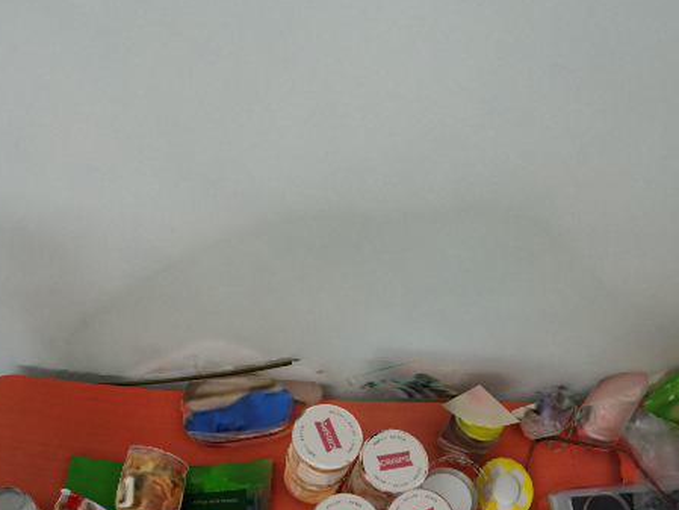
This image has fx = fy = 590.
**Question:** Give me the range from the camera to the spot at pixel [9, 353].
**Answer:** 831 mm.

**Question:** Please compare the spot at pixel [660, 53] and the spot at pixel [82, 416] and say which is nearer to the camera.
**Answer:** The spot at pixel [660, 53].

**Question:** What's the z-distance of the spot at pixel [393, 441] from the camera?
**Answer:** 705 mm.

